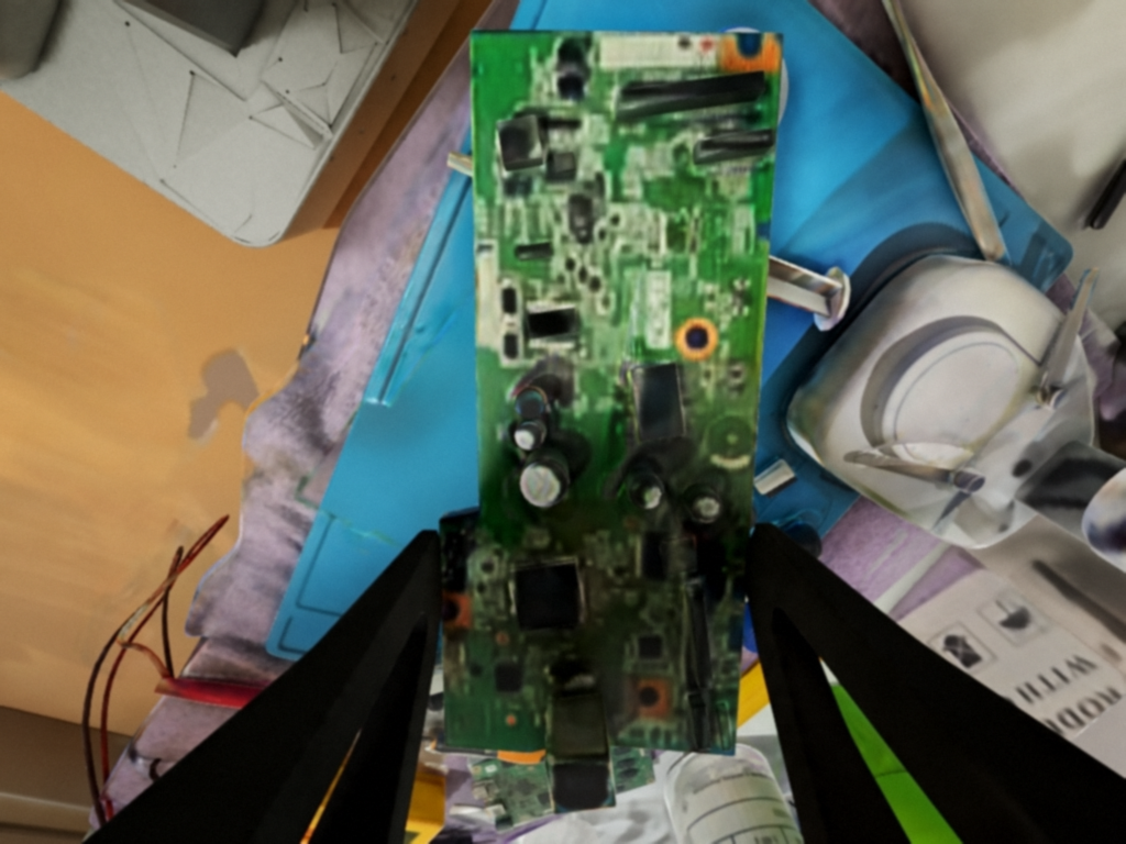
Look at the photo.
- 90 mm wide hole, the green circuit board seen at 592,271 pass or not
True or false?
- True.
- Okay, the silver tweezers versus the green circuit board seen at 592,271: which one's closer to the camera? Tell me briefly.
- The closer one is the green circuit board.
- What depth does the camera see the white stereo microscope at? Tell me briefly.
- That's 193 mm.
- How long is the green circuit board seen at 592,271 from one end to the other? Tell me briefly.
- 139 mm or so.
